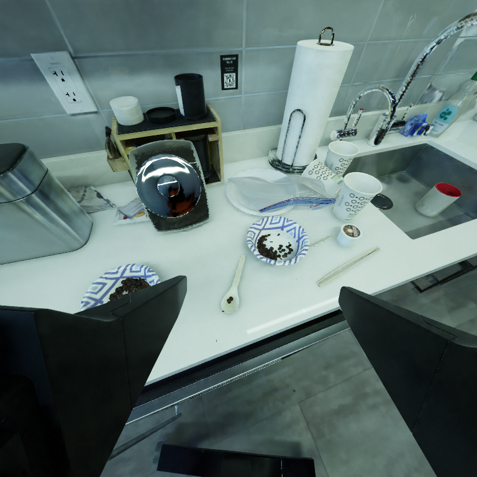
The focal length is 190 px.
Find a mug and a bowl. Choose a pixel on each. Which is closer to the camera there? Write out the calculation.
Mug: pixel (443, 195), depth: about 73.0 cm
Bowl: pixel (277, 225), depth: about 51.6 cm
Depths: 51.6 < 73.0
Closer: bowl
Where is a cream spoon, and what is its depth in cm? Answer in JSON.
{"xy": [230, 307], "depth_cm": 40.0}
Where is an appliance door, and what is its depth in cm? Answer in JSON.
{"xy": [200, 379], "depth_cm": 37.6}
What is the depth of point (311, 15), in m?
0.503
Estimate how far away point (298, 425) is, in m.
0.918
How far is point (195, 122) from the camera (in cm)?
48.9
